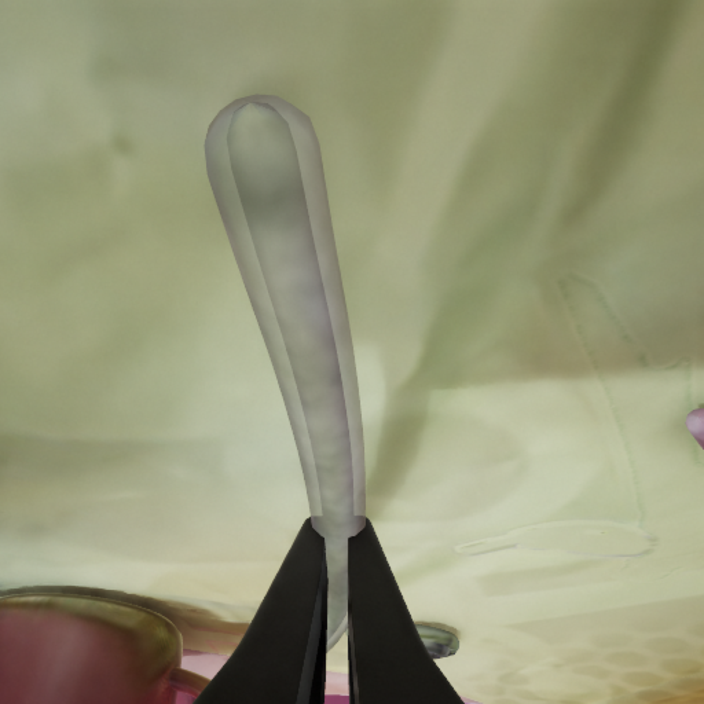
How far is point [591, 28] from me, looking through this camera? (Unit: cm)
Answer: 7.0cm
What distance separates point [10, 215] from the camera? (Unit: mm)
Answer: 93mm
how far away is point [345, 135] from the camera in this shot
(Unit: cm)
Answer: 8.1cm
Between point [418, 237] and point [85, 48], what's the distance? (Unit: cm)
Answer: 5.0cm
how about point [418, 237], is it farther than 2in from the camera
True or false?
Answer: true
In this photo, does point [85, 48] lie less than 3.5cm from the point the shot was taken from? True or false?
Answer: false
